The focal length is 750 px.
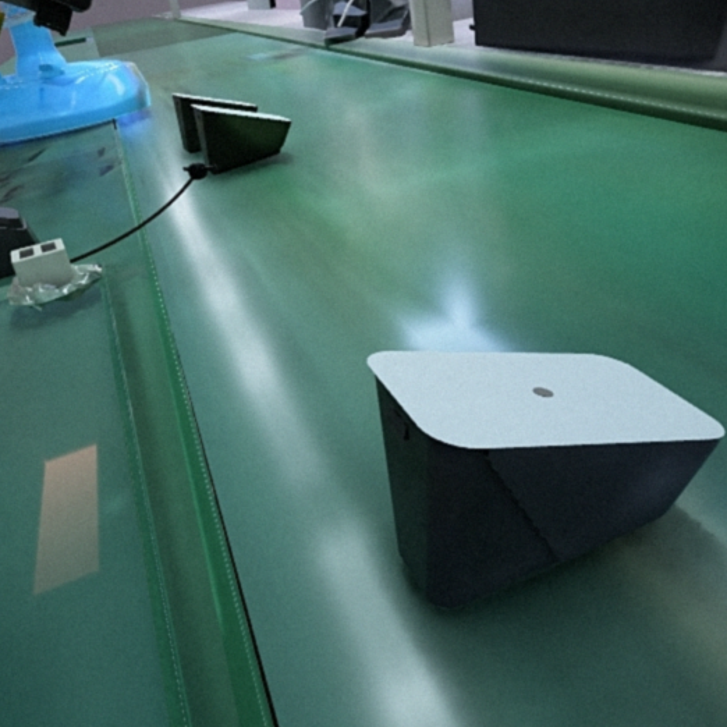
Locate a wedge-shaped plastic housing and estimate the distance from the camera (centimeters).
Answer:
[518,475], 13.4 centimeters

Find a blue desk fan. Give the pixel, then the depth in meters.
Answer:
(46, 75), 0.771 meters

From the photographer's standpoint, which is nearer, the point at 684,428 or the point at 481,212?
the point at 684,428

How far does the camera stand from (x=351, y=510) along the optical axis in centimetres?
19.0

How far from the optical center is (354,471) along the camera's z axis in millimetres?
204

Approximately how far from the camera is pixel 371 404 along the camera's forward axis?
0.764ft

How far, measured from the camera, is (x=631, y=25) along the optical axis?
24.84 inches

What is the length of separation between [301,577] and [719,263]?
20.4cm

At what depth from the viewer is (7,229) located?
369mm

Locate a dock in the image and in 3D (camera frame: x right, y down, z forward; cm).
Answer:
(256, 142), at (-7.7, -15.9, 53.7)

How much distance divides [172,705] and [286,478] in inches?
3.31

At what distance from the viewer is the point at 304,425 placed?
0.229 m

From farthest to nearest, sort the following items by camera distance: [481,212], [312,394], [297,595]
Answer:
[481,212] → [312,394] → [297,595]

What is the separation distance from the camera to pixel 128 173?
1.787 ft

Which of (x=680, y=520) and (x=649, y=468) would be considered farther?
(x=680, y=520)

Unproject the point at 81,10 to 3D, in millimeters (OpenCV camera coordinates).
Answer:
(-196, -245, 515)

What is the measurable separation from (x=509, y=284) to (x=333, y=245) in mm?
106

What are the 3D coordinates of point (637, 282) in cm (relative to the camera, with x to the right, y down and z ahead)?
(10.3, -3.1, 28.0)

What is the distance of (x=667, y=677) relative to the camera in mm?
136

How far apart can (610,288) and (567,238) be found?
58 mm
